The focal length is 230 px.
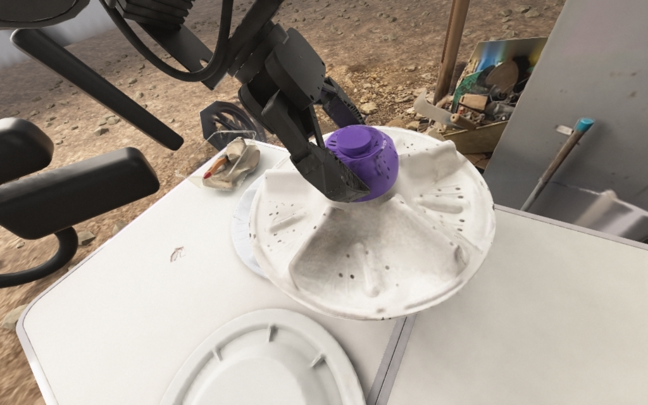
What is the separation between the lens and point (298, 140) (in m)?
0.185

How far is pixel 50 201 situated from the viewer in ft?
3.707

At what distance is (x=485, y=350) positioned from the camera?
11.04 inches

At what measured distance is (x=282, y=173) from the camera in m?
0.324

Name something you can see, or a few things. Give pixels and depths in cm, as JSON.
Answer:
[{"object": "broom handle", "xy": [579, 132], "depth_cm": 62.5}, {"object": "white pulsator", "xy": [429, 231], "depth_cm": 22.9}]

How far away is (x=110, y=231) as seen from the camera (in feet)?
5.108

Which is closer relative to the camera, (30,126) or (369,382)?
(369,382)

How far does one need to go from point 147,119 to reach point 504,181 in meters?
1.721

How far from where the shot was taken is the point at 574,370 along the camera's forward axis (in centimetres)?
25.6

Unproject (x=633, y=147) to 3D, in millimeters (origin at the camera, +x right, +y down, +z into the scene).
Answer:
(787, -141, 589)

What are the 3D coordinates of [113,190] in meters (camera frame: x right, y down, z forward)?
(-1.145, -0.064, 1.262)

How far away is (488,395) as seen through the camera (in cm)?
25.5

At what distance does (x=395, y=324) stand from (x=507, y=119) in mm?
1104

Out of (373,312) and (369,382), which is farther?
(369,382)

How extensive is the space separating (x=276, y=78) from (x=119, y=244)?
0.546 metres

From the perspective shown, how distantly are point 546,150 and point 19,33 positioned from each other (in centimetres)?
190.5

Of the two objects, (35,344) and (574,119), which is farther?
(574,119)

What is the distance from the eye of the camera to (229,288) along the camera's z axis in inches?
15.31
